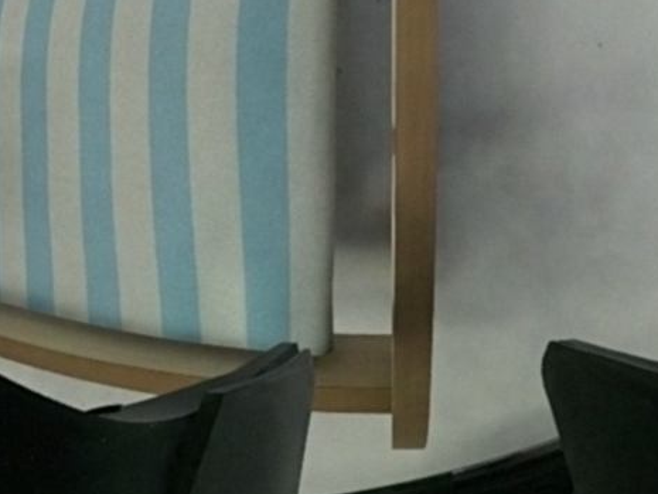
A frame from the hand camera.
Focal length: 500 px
1. What's the distance to the point at x=163, y=382 from the camera position? Reply in plain English.
Roughly 18.9 cm from the viewpoint.
2. What's the depth of the point at x=326, y=428 in this frame? Reply in plain English.
Close to 33.5 cm.
3. Need depth of the point at x=398, y=353 from the camera. Reply in plain English.
14.9 cm, roughly.
4. How much distance separates the camera from the point at x=529, y=334? Reply in plain English.
Close to 30.3 cm.
5. Checking: how far is the point at x=494, y=198 from my camera right now? Reply in plain English.
28.5 cm, roughly.
